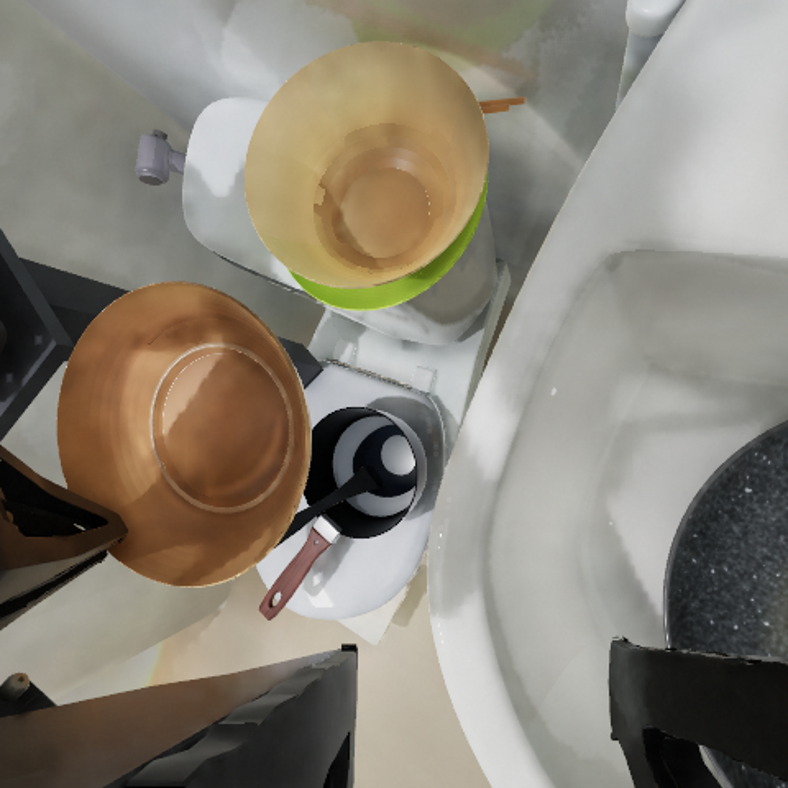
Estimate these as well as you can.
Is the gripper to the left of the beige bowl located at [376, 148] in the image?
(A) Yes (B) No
B
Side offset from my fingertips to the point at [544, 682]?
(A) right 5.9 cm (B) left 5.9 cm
A
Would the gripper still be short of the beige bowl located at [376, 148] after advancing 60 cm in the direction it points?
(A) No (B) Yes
A
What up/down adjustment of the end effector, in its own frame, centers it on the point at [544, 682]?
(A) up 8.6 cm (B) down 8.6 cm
B
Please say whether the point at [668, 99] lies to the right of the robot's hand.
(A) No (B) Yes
B
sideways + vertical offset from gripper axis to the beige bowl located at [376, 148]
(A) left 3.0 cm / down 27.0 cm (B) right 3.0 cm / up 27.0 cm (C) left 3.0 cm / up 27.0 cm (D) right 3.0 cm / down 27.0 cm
C
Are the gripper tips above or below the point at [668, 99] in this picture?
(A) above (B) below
B
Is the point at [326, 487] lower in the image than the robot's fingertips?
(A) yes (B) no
B
